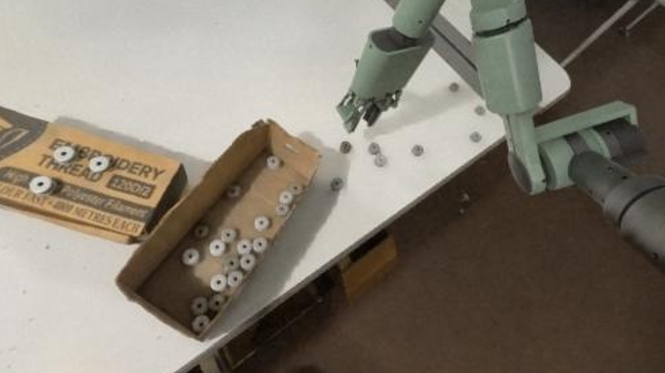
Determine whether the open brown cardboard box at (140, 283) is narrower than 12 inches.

yes

